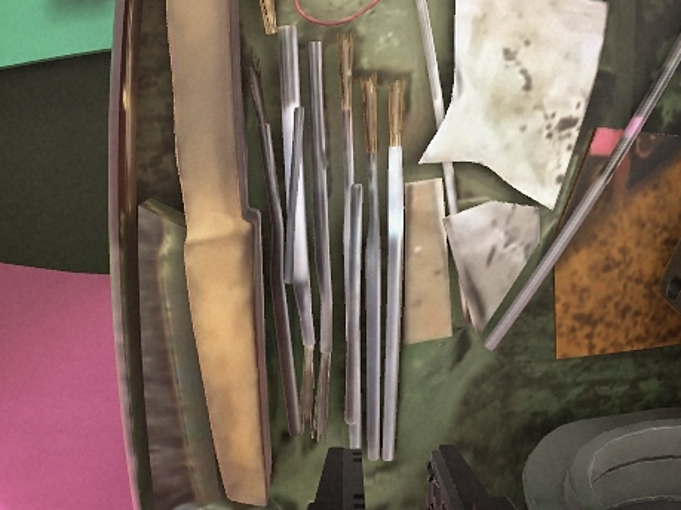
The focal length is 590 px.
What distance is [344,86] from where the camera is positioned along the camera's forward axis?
0.625 ft

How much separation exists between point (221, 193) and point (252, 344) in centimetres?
5.0

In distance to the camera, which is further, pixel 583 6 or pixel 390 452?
pixel 390 452

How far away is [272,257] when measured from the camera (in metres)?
0.20

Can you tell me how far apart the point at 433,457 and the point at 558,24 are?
0.495 ft

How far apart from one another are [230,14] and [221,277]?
3.23 inches

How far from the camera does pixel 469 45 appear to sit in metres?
0.19

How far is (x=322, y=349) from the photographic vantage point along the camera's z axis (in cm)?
21.5

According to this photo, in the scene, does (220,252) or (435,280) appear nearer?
(220,252)

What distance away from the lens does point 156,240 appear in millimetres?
186

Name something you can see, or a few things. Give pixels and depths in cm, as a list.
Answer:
- grey paper [503,240]: 20.8 cm
- thin grey rod [425,25]: 18.7 cm
- long brown strip [221,399]: 19.3 cm
- tan card [431,282]: 21.2 cm
- white paper sheet [515,111]: 19.3 cm

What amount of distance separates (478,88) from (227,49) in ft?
0.28

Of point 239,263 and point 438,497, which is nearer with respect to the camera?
point 438,497

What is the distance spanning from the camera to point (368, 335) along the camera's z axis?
0.706 ft

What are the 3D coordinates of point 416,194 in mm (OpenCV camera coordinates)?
(27, -21, 204)

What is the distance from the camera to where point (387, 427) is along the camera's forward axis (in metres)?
0.23

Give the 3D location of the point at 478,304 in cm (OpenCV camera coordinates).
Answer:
(5.1, 1.9, 21.3)

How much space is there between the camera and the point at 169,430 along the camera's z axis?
20.5cm
